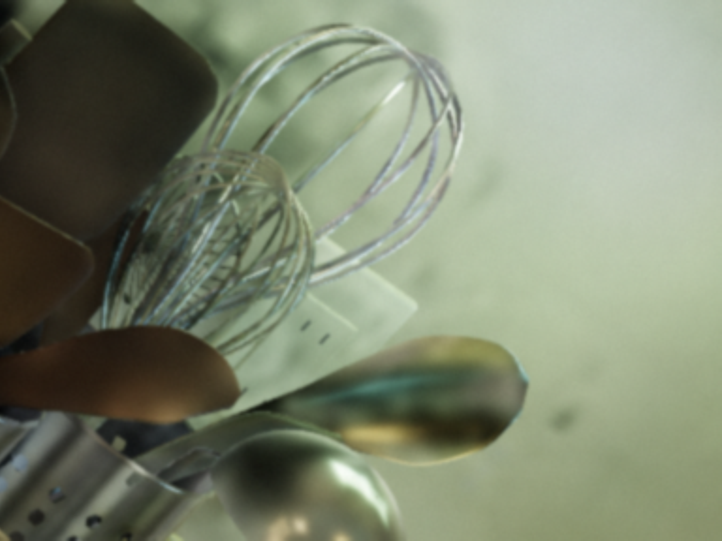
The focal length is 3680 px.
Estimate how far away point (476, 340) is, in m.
1.45
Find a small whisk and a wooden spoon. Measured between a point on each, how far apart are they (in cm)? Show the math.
Small whisk: pixel (271, 181), depth ≈ 138.4 cm
Wooden spoon: pixel (145, 355), depth ≈ 134.4 cm
Gap in the image plane ≈ 8.0 cm
Depth gap = 138.4 − 134.4 = 4.0 cm
Total distance = √(gap in the image plane² + depth gap²) = √(8.0² + 4.0²) = 8.9 cm
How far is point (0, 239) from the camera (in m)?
1.33
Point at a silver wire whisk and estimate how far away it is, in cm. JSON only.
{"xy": [420, 66], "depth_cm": 148.4}
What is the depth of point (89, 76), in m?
1.35
